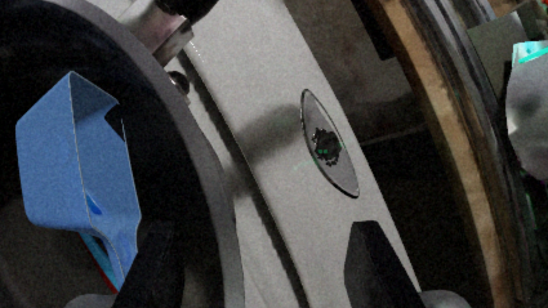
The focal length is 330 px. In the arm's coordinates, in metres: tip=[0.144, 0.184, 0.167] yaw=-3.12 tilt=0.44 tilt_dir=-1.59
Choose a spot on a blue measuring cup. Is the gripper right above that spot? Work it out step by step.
Blue measuring cup: pixel (72, 130)
Going straight down, the gripper lands at: (254, 199)
Gap right in the image ≈ -0.082 m
Gap up in the image ≈ 0.037 m
Image right, in the arm's axes = (cos(yaw), sin(yaw)) = (cos(-3.12), sin(-3.12)) = (-1.000, -0.022)
Image up, in the arm's axes = (-sin(yaw), cos(yaw)) = (0.022, -1.000)
Move = gap right × image right + gap up × image up = -0.082 × (-1.000, -0.022) + 0.037 × (0.022, -1.000) = (0.083, -0.035) m
Target = tip + move = (0.144, 0.184) + (0.083, -0.035) = (0.227, 0.149) m
Distance to move = √(0.083² + (-0.035)²) = 0.090 m
Lined up (within 0.02 m)? 0.090 ≥ 0.02, so no
